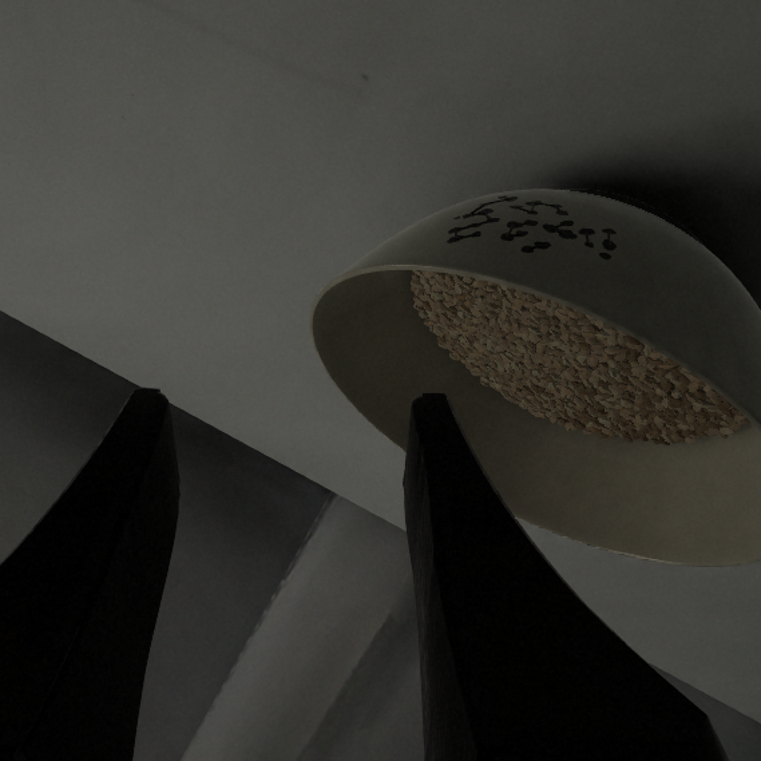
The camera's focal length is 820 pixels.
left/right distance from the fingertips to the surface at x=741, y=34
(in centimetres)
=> It comes to 8.5 cm right.
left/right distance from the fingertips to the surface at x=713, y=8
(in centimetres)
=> It comes to 7.9 cm right.
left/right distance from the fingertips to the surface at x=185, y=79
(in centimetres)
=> It comes to 3.8 cm left.
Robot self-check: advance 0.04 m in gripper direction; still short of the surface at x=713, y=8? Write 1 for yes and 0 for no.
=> 1
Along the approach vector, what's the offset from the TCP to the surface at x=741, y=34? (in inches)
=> The surface at x=741, y=34 is 2.3 in ahead.
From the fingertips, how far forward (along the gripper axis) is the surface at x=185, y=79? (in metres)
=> 0.156 m along the approach axis.
